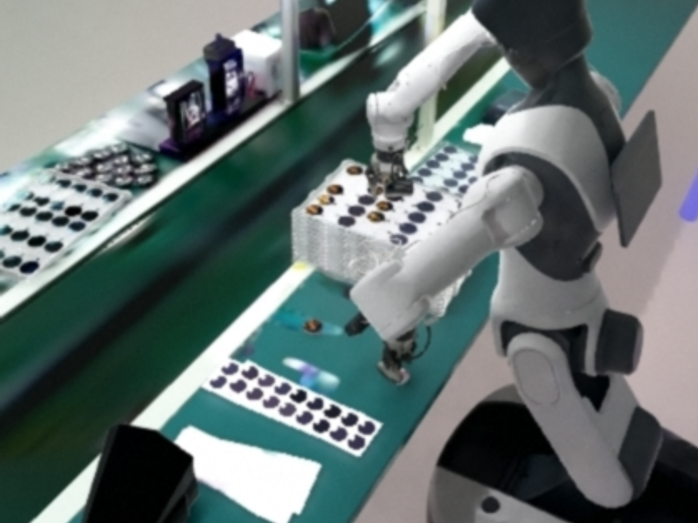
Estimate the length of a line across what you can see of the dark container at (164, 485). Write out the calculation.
Real size ≈ 18.3 cm
Edges: (90, 492), (186, 521)
Size in pixels = √((186 − 90)² + (521 − 492)²) = 100 px
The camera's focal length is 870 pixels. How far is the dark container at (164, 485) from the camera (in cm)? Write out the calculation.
Distance from the camera = focal length × real size / size in pixels = 870 × 18.3 / 100 = 159.2 cm
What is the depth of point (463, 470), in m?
2.365
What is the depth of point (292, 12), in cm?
266.8
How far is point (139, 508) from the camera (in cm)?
148.8
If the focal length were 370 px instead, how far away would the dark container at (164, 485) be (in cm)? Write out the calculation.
Distance from the camera = focal length × real size / size in pixels = 370 × 18.3 / 100 = 67.7 cm
